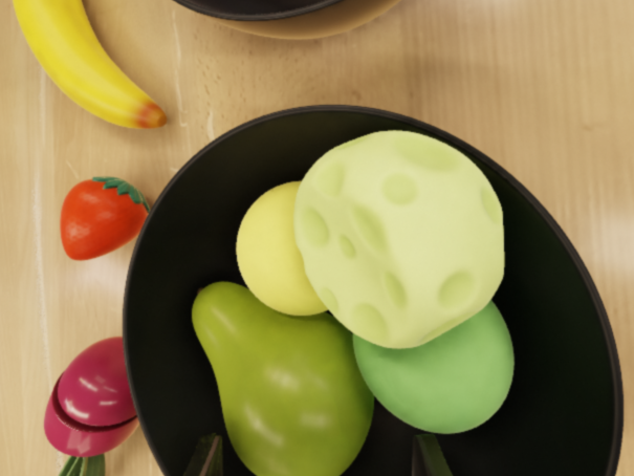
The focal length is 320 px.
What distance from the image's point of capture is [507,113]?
14.4cm

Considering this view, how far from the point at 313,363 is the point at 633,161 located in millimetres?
158

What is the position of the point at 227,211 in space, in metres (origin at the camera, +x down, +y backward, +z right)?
(-0.016, -0.161, -0.046)

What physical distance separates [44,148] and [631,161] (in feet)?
1.17

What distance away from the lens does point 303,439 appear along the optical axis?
12.6cm

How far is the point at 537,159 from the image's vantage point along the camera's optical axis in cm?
14.5

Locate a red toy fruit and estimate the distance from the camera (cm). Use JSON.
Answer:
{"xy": [100, 204], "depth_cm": 17.1}

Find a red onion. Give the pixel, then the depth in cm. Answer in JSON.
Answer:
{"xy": [73, 473], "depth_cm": 21.5}

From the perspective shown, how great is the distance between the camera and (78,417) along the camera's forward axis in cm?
18.1

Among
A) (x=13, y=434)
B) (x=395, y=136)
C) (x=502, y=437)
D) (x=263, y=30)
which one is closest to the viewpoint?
(x=395, y=136)

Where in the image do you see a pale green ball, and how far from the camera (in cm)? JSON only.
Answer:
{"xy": [396, 258], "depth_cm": 7.4}

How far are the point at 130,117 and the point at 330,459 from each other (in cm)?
19.3

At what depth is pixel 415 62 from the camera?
0.15 m

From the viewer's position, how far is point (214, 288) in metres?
0.16

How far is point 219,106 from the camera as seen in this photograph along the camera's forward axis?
0.601 ft

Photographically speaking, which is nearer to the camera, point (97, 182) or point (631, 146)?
point (631, 146)

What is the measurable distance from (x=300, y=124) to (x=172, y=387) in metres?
0.13

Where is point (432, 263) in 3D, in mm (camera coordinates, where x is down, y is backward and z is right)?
(4, -73, 25)

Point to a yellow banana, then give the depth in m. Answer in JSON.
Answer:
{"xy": [60, 4], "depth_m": 0.171}

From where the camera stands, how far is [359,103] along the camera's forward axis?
160 mm
